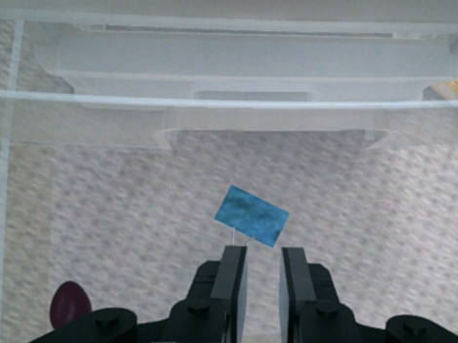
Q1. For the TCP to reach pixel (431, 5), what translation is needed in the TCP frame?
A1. 6.2 centimetres to the right, 8.5 centimetres up, 5.5 centimetres forward

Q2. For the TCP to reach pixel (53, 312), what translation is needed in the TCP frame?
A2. 8.5 centimetres to the left, 3.2 centimetres down, 4.4 centimetres forward

